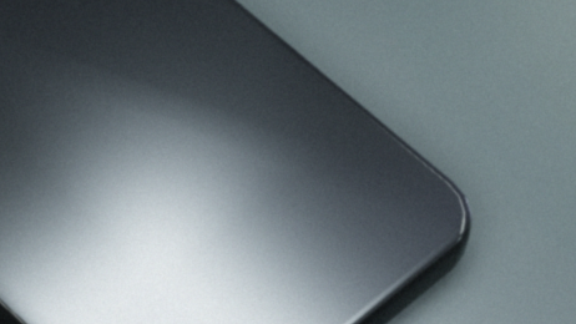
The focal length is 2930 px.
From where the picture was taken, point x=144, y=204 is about 45.2 centimeters away.
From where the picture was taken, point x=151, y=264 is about 44.6 centimeters away.
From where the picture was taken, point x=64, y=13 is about 47.3 centimeters away.
